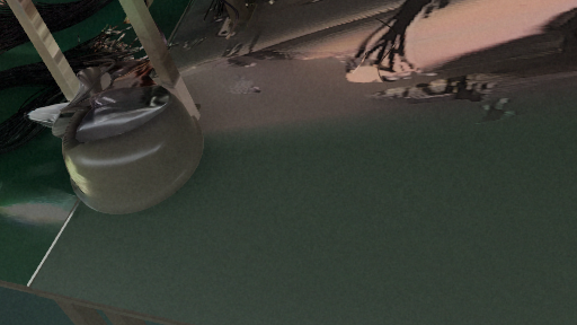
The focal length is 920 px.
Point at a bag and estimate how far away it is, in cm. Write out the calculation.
Pixel: (108, 110)
Opposite edges: (82, 120), (172, 97)
Span in the image = √((172 − 82)² + (120 − 97)²) = 93 px
Real span ≈ 18.4 cm
Depth = focal length × real span / span in the image = 920 × 18.4 / 93 = 182.0 cm
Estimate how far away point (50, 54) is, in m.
1.965
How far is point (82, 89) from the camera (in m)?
1.955
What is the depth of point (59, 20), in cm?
230.8
